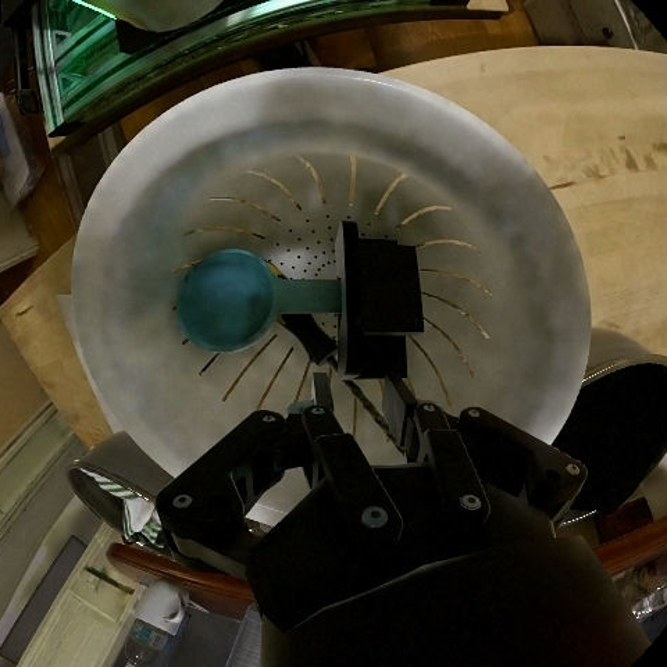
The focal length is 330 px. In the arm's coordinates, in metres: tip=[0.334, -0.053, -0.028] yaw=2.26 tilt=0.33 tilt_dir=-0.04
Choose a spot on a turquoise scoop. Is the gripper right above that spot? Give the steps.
Turquoise scoop: at (368, 330)
Going straight down, the gripper lands at: (356, 372)
Gap right in the picture: about 0.004 m
Gap up in the picture: about 0.022 m
Picture right, in the arm's axes = (cos(yaw), sin(yaw)) = (cos(2.26), sin(2.26)) = (-0.636, 0.772)
Picture up, in the arm's axes = (-sin(yaw), cos(yaw)) = (-0.772, -0.636)
Move = gap right * picture right + gap up * picture up = 0.004 * (-0.636, 0.772) + 0.022 * (-0.772, -0.636) = (-0.020, -0.011) m
Target = tip + move = (0.334, -0.053) + (-0.020, -0.011) = (0.314, -0.064) m
Length of the move = sqrt((-0.020)^2 + (-0.011)^2) = 0.023 m
Lined up (within 0.02 m)? 0.023 >= 0.02, so no
